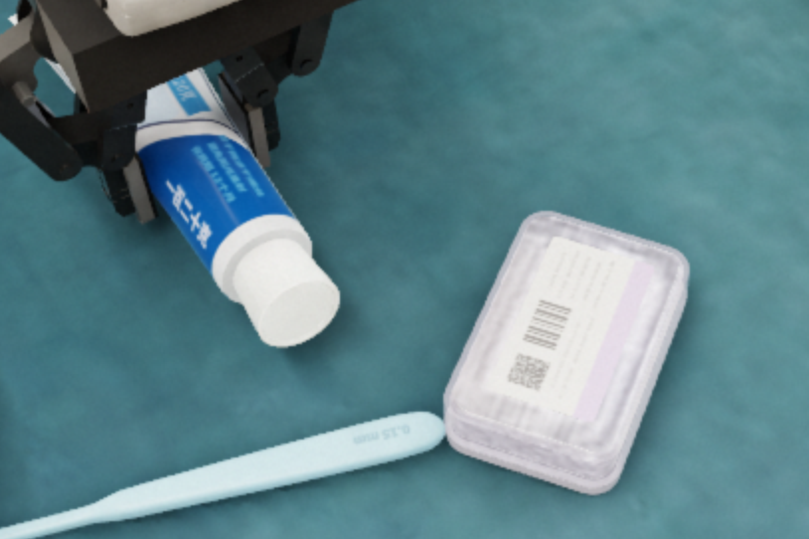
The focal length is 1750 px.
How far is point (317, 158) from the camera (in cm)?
68.3
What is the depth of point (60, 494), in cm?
59.8
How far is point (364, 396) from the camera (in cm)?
62.5
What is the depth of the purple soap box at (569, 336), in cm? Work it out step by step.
Real span ≈ 9.7 cm
Endpoints: (518, 471), (610, 228)
Span in the image = √((610 - 518)² + (471 - 228)²) = 260 px
Depth = focal length × real span / span in the image = 1750 × 9.7 / 260 = 65.3 cm
